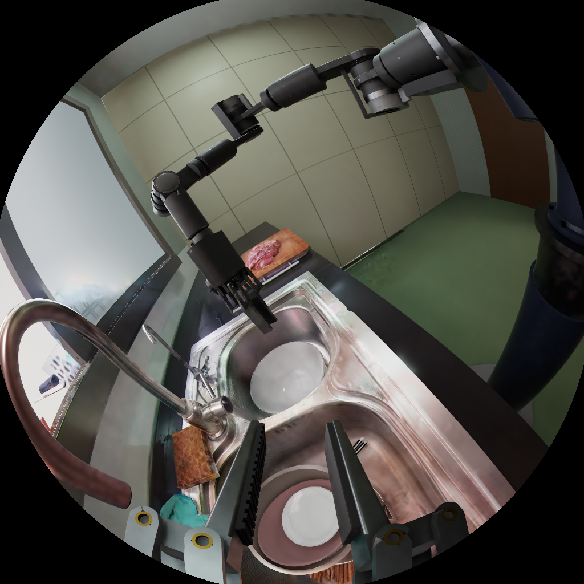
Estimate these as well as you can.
distance from the small steel filter tap at (151, 338) to the steel faucet spout at (67, 314) is roughly 132mm
The depth of the small steel filter tap at (151, 338) is 248mm.
The real-world distance between the metallic faucet valve at (224, 407) and the saucer at (313, 505) is approximately 228mm.
The photo places the steel faucet spout at (67, 314) at a depth of 132mm.
The estimated depth of point (274, 228) from the camera is 1229mm.
Measured point to point, point (157, 468) and point (274, 228) are 1251mm apart.
